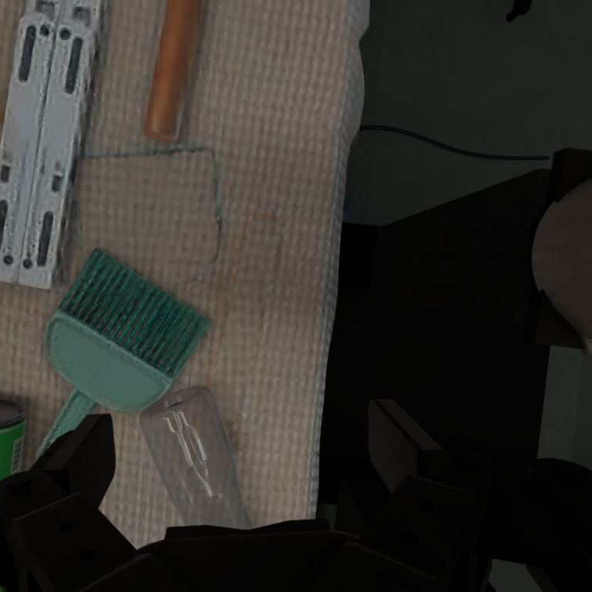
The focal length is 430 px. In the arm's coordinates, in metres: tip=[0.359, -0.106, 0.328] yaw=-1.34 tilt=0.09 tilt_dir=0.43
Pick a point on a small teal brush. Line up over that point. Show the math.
Small teal brush: pixel (74, 348)
Spot straight below the gripper: (240, 335)
Offset right in the picture: about -0.147 m
Offset up in the picture: about -0.005 m
Picture right, in the arm's axes = (cos(yaw), sin(yaw)) = (cos(-1.34), sin(-1.34)) = (0.229, -0.973)
Picture up, in the arm's axes = (-sin(yaw), cos(yaw)) = (0.973, 0.229)
Move = offset right * picture right + offset up * picture up = -0.147 * (0.229, -0.973) + (-0.005) * (0.973, 0.229) = (-0.039, 0.142) m
New position = tip + move = (0.359, -0.106) + (-0.039, 0.142) = (0.320, 0.036) m
Distance to move = sqrt((-0.039)^2 + 0.142^2) = 0.147 m
Lined up before moving (within 0.02 m)? 0.147 >= 0.02, so no
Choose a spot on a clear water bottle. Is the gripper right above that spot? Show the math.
Clear water bottle: pixel (203, 469)
Spot straight below the gripper: (240, 335)
Offset right in the picture: about -0.033 m
Offset up in the picture: about -0.095 m
Picture right, in the arm's axes = (cos(yaw), sin(yaw)) = (cos(-1.34), sin(-1.34)) = (0.229, -0.973)
Picture up, in the arm's axes = (-sin(yaw), cos(yaw)) = (0.973, 0.229)
Move = offset right * picture right + offset up * picture up = -0.033 * (0.229, -0.973) + (-0.095) * (0.973, 0.229) = (-0.100, 0.010) m
New position = tip + move = (0.359, -0.106) + (-0.100, 0.010) = (0.259, -0.096) m
Distance to move = sqrt((-0.100)^2 + 0.010^2) = 0.100 m
Lined up (within 0.02 m)? 0.100 >= 0.02, so no
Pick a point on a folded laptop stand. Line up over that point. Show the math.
Folded laptop stand: pixel (14, 238)
Spot straight below the gripper: (240, 335)
Offset right in the picture: about -0.191 m
Offset up in the picture: about 0.094 m
Picture right, in the arm's axes = (cos(yaw), sin(yaw)) = (cos(-1.34), sin(-1.34)) = (0.229, -0.973)
Picture up, in the arm's axes = (-sin(yaw), cos(yaw)) = (0.973, 0.229)
Move = offset right * picture right + offset up * picture up = -0.191 * (0.229, -0.973) + 0.094 * (0.973, 0.229) = (0.048, 0.207) m
New position = tip + move = (0.359, -0.106) + (0.048, 0.207) = (0.407, 0.101) m
Distance to move = sqrt(0.048^2 + 0.207^2) = 0.212 m
Lined up before moving (within 0.02 m)? 0.212 >= 0.02, so no
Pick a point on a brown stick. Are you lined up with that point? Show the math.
Brown stick: pixel (186, 29)
Spot straight below the gripper: (240, 335)
Offset right in the picture: about -0.033 m
Offset up in the picture: about 0.255 m
Picture right, in the arm's axes = (cos(yaw), sin(yaw)) = (cos(-1.34), sin(-1.34)) = (0.229, -0.973)
Picture up, in the arm's axes = (-sin(yaw), cos(yaw)) = (0.973, 0.229)
Move = offset right * picture right + offset up * picture up = -0.033 * (0.229, -0.973) + 0.255 * (0.973, 0.229) = (0.241, 0.091) m
New position = tip + move = (0.359, -0.106) + (0.241, 0.091) = (0.600, -0.015) m
Distance to move = sqrt(0.241^2 + 0.091^2) = 0.258 m
Lined up (within 0.02 m)? 0.258 >= 0.02, so no
